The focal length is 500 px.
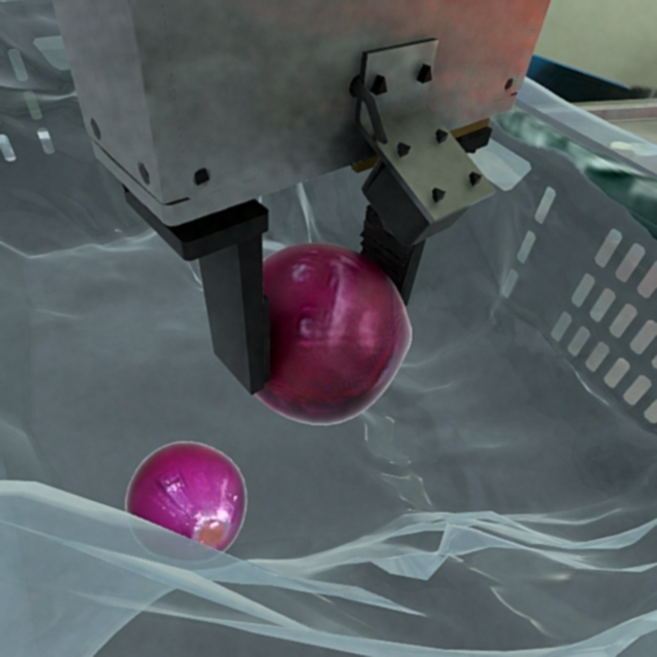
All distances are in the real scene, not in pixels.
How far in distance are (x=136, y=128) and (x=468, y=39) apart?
102mm

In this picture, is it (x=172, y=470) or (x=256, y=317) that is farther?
(x=172, y=470)

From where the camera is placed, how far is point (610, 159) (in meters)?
0.280

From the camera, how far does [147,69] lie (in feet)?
0.309

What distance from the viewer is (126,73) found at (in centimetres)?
9.9

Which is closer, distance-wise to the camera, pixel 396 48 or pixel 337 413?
pixel 396 48

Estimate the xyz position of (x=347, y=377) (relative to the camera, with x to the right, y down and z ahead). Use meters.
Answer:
(0.008, 0.019, 0.201)

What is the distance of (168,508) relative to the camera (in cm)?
27.8

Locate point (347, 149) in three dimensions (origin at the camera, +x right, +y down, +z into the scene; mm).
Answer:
(5, -51, 142)

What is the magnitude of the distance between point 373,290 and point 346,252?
0.022 m

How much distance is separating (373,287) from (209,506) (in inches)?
6.37

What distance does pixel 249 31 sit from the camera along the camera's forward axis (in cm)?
10.3

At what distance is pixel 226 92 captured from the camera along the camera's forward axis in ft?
0.353

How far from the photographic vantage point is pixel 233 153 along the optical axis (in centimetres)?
11.8

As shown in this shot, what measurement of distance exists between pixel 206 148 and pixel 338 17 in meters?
0.043

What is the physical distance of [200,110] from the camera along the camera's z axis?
4.18 inches

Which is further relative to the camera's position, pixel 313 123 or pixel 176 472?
pixel 176 472
